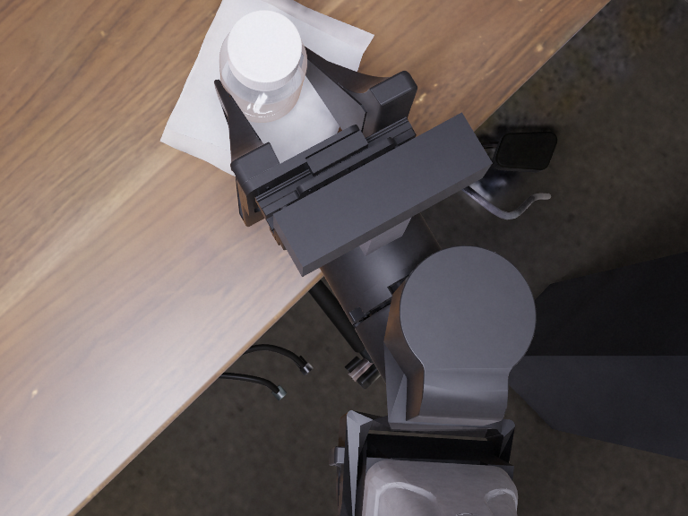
### What is the depth value of the point at (534,86)? [mm] Answer in JSON.
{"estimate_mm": 1567}

### What is the depth value of the point at (138,404)? [mm] Answer in JSON.
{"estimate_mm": 626}

### What is the depth value of the point at (98,184)? [mm] Answer in JSON.
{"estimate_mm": 635}

### What is the depth value of the point at (270,354)? [mm] Answer in JSON.
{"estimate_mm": 1502}

### What is the depth value of the point at (672,293)? [mm] Answer in JSON.
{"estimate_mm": 987}

